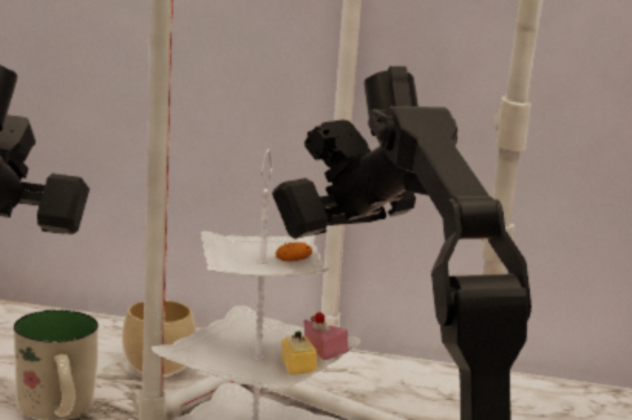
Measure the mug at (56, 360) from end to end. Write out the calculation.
Actual size ≈ 14.8 cm
Edge pixels: (56, 310), (56, 419)
Apparent size = 419 - 310 = 109 px
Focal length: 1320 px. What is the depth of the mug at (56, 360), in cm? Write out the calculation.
Distance from the camera = focal length · actual size / apparent size = 1320 · 14.8 / 109 = 179.2 cm
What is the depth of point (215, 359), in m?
1.59
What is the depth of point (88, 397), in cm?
169.8
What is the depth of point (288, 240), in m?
1.63
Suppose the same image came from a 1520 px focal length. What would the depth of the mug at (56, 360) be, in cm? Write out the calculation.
Distance from the camera = focal length · actual size / apparent size = 1520 · 14.8 / 109 = 206.4 cm
